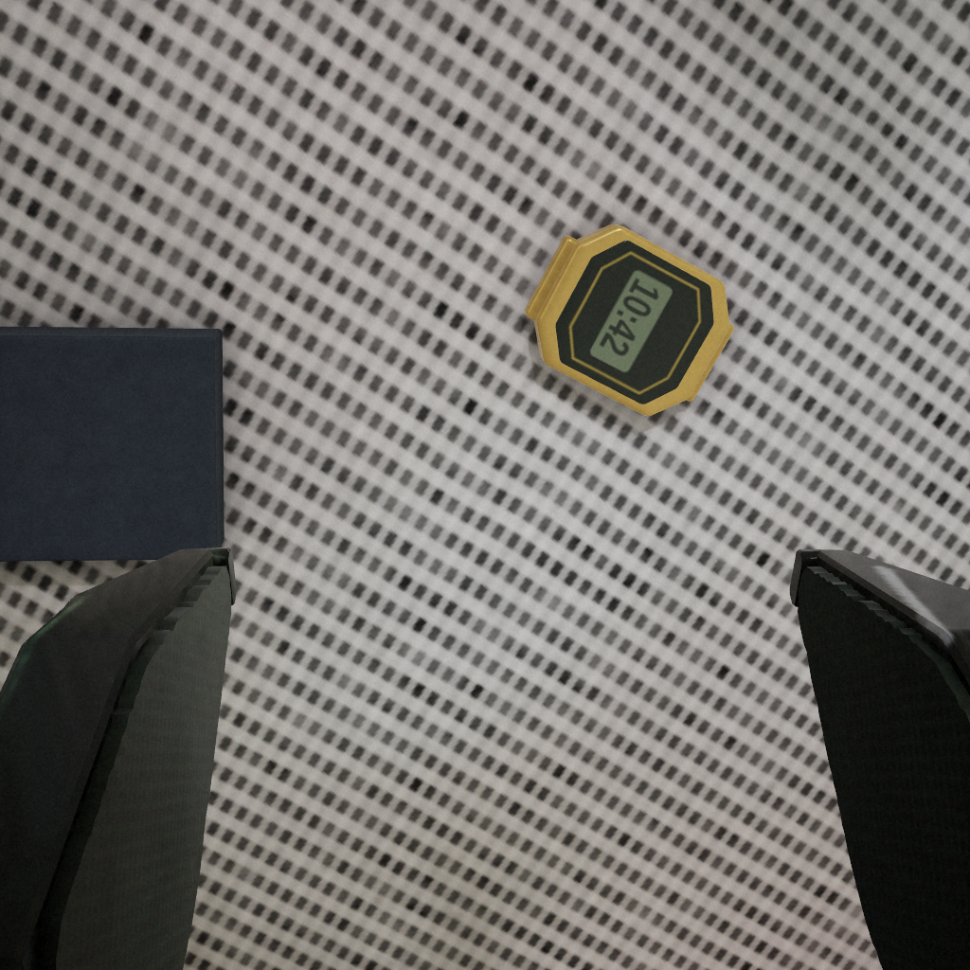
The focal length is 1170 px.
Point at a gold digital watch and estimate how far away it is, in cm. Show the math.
Location: (660, 316)
Opposite edges: (543, 273), (714, 365)
Span in the image = sqrt((714 - 543)^2 + (365 - 273)^2) = 194 px
True span ≈ 4.0 cm
Depth = focal length * true span / span in the image = 1170 * 4.0 / 194 = 24.1 cm
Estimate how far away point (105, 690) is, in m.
0.073
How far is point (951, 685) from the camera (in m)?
0.076
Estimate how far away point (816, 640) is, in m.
0.104
